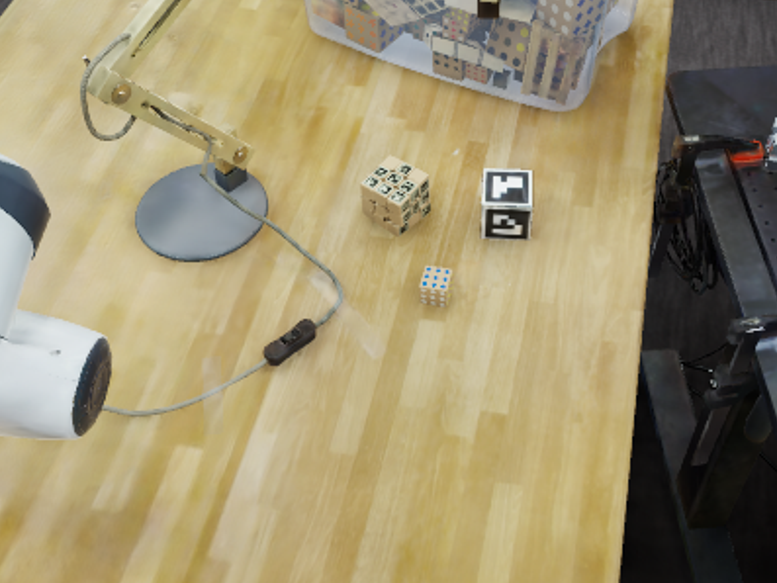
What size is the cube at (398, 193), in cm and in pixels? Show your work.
Physical span ≈ 8.3 cm
Endpoints: (372, 220), (422, 170)
Apparent span = sqrt((422 - 372)^2 + (220 - 170)^2) = 71 px
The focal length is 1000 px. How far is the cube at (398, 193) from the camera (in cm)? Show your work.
Distance from the camera = focal length * physical span / apparent span = 1000 * 8.3 / 71 = 116.9 cm
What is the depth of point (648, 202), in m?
1.157
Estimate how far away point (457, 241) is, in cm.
111.8
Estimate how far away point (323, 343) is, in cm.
102.9
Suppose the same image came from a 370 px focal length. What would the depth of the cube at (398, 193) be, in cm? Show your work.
Distance from the camera = focal length * physical span / apparent span = 370 * 8.3 / 71 = 43.3 cm
